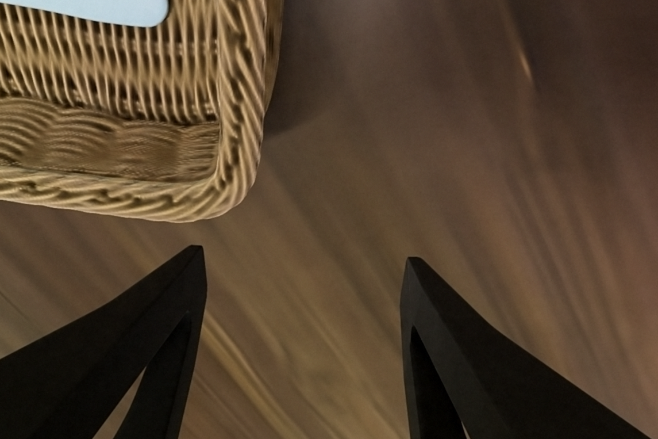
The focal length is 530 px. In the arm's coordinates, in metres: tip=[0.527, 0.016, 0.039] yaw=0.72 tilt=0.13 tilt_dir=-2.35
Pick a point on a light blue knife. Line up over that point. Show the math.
Light blue knife: pixel (146, 0)
Where the gripper would land: (359, 64)
Error right in the image: about -0.088 m
Error up in the image: about 0.025 m
Image right, in the arm's axes = (cos(yaw), sin(yaw)) = (cos(0.72), sin(0.72)) = (0.752, 0.659)
Image up, in the arm's axes = (-sin(yaw), cos(yaw)) = (-0.659, 0.752)
Move = error right * image right + error up * image up = -0.088 * (0.752, 0.659) + 0.025 * (-0.659, 0.752) = (-0.083, -0.039) m
New position = tip + move = (0.527, 0.016) + (-0.083, -0.039) = (0.444, -0.023) m
Length of the move = sqrt((-0.083)^2 + (-0.039)^2) = 0.092 m
Lined up before the move (within 0.02 m)? 0.092 >= 0.02, so no
